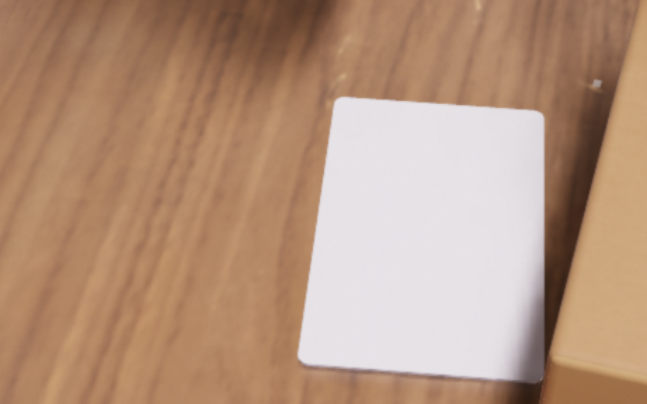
- I'm trying to tell which is farther from the camera, point <646, 393> or point <359, 219>.
- Point <359, 219>
- Depth reading at point <590, 164>?
- 37.1 centimetres
- Measure point <560, 230> to point <590, 164>, straight line.
- 2.5 centimetres
- Judge whether the white card near <441, 279> lies more than 10 centimetres away from the camera. Answer yes or no.
- Yes
- How far away does point <257, 383> sit from the point where this was shot?
- 32.4 centimetres
- How far off is point <249, 32> from whoever took this picture?
- 40.6 centimetres
